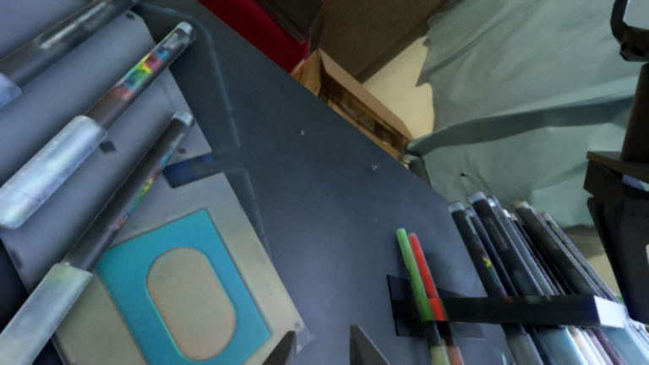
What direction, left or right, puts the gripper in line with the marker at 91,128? To grasp the marker at 91,128, the jaws have to slide left.
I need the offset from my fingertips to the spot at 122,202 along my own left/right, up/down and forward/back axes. The end effector reaches the spot at 122,202 with its fingertips after moving 0.088 m left, 0.046 m up and 0.028 m forward.
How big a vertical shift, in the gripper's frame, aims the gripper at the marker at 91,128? In gripper coordinates, the vertical delta from the gripper's pointing axis to the marker at 91,128 is 0.078 m up.
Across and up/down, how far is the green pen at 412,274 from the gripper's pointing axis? To center the green pen at 412,274 on the tool axis, the gripper moves 0.071 m right and 0.037 m down.
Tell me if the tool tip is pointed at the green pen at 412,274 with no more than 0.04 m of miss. No.
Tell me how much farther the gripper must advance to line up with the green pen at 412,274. The along-axis distance from the fingertips to the green pen at 412,274 works out to 0.110 m.
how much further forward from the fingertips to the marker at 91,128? Along where the gripper points, the separation between its tips and the marker at 91,128 is 0.036 m.
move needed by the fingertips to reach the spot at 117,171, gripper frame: Reaching the spot at 117,171 means the fingers travel 0.099 m left, 0.058 m up and 0.042 m forward.
